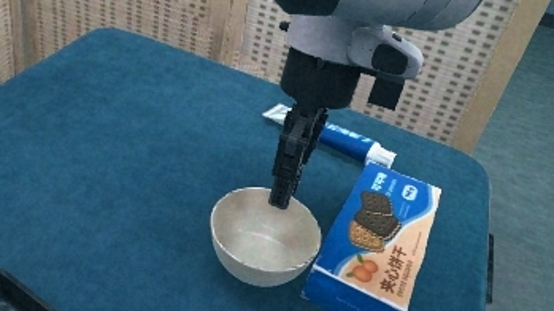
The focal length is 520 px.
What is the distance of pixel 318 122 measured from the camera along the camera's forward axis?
1.774 ft

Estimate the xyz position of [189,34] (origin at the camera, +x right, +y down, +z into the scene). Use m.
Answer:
(-0.179, -0.249, 1.048)

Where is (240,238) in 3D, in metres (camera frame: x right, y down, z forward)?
(-0.043, 0.095, 0.605)

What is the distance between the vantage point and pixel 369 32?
47.9 centimetres

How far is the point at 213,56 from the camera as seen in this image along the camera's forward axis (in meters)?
1.054

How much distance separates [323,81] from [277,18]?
0.506 meters

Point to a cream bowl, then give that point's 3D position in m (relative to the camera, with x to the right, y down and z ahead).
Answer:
[270, 237], at (-0.009, 0.094, 0.615)

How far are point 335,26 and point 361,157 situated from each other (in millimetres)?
313

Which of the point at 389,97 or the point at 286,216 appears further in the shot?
the point at 286,216

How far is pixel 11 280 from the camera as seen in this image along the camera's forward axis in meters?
0.464

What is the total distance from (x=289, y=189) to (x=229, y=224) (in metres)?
0.086

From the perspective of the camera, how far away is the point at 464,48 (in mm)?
896

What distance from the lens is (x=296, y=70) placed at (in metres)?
0.512

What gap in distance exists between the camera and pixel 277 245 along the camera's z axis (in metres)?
0.610

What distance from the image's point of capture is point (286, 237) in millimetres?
611

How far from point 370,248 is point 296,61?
0.217m
